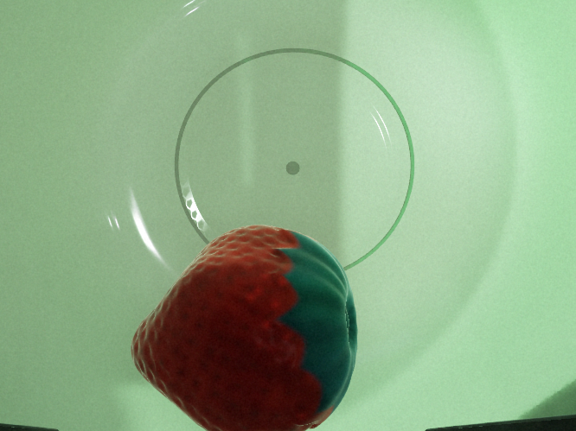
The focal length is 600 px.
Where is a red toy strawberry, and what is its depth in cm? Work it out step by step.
Pixel: (276, 304)
Edge pixels: (192, 420), (332, 254)
Span in pixels = sqrt((332 - 192)^2 + (420 - 254)^2) = 217 px
Physical span: about 4.4 cm
Depth = focal length * physical span / span in pixels = 600 * 4.4 / 217 = 12.2 cm
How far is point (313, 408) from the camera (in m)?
0.114
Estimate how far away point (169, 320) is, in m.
0.118
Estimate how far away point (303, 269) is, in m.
0.119
